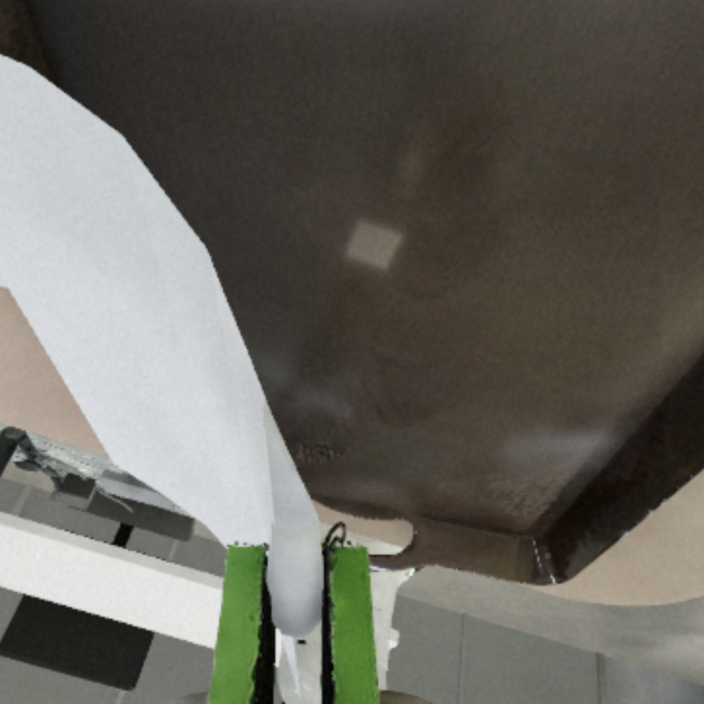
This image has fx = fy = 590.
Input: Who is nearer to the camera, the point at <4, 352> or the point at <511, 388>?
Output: The point at <511, 388>.
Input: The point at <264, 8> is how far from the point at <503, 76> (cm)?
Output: 7.0 cm.
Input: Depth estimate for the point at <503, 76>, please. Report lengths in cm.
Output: 17.2 cm.
